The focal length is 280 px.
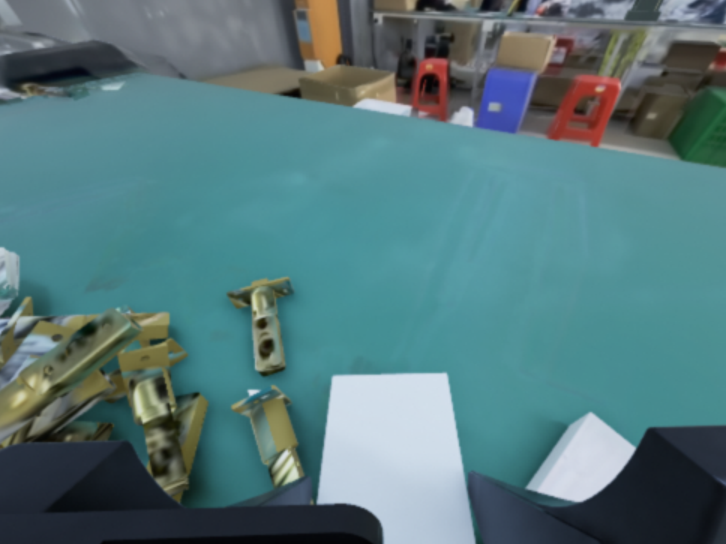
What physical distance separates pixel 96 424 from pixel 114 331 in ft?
0.207

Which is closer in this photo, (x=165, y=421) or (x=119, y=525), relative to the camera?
(x=119, y=525)

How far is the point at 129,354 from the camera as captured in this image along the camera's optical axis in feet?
0.655

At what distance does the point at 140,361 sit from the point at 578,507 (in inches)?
9.66

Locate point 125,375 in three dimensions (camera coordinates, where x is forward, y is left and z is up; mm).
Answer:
(207, 152, -72)

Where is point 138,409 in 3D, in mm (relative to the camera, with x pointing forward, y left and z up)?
(193, 135, -89)

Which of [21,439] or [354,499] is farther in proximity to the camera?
[21,439]

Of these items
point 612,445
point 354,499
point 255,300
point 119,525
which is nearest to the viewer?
point 119,525

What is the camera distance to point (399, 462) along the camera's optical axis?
136mm

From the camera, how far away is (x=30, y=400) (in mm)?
172

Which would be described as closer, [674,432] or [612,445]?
[674,432]

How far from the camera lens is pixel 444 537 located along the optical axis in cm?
11.4

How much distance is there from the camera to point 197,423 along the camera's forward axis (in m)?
0.213

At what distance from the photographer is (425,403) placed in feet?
0.505

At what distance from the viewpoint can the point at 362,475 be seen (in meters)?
0.135

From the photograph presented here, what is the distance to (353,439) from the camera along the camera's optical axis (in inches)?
5.76

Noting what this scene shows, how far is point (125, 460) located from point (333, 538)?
0.037 meters

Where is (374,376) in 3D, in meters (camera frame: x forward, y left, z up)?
(0.169, -0.011, -0.066)

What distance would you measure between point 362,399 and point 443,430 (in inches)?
1.87

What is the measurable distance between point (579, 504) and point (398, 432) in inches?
3.99

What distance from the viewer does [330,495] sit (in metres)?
0.131

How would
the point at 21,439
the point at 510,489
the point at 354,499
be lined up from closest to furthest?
the point at 510,489
the point at 354,499
the point at 21,439

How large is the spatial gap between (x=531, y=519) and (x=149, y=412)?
8.41 inches
